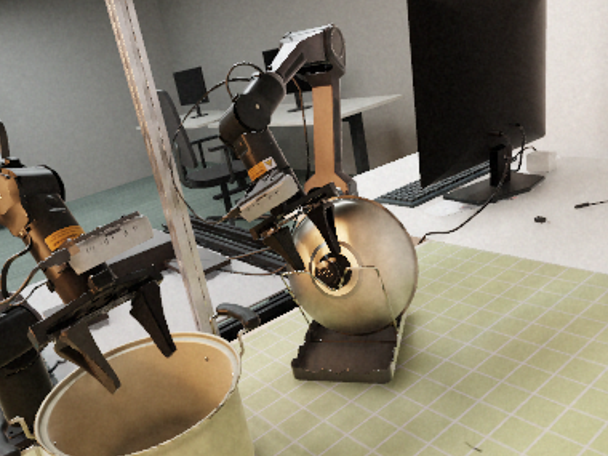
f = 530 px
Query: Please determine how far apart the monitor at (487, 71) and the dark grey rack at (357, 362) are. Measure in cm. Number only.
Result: 85
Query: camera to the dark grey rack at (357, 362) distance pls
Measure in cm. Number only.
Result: 76
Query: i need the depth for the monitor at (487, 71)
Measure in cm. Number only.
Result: 130
